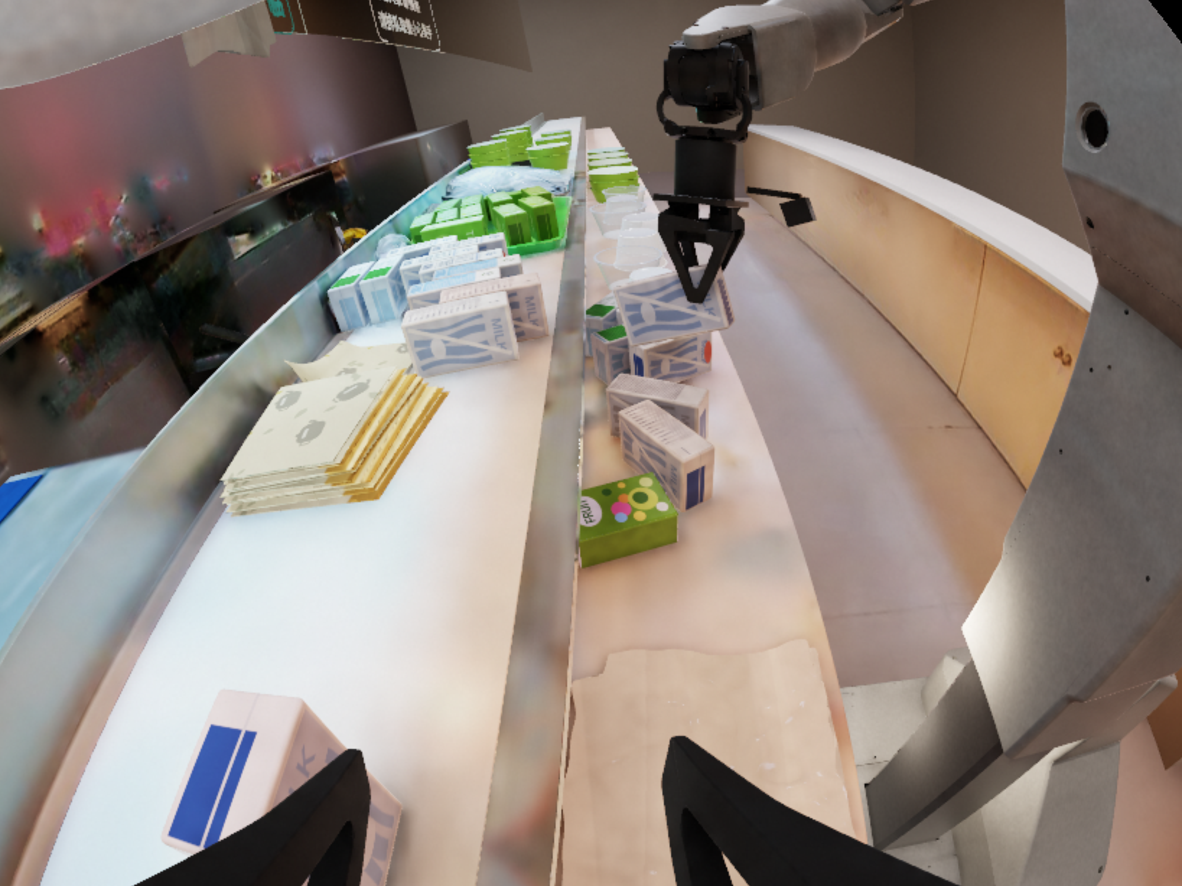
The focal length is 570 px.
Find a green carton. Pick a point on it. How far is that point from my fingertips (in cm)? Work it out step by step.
Where the fingertips would meet: pixel (515, 770), depth ≈ 10.7 cm
Green carton: pixel (642, 508), depth ≈ 48.6 cm
Ahead = object depth - fingertip depth = 48.6 - 10.7 = 37.9 cm
Right of the fingertips ≈ 11.4 cm
Down from the fingertips ≈ -6.3 cm
Total distance = √(ahead² + right² + down²) = √(37.9² + 11.4² + (-6.3)²) = 40.1 cm
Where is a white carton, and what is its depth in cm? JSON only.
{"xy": [660, 296], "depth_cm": 50.1}
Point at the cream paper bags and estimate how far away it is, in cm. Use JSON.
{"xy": [341, 400], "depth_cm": 48.2}
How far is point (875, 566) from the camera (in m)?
1.32
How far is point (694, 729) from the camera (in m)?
0.36
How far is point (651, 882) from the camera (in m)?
0.29
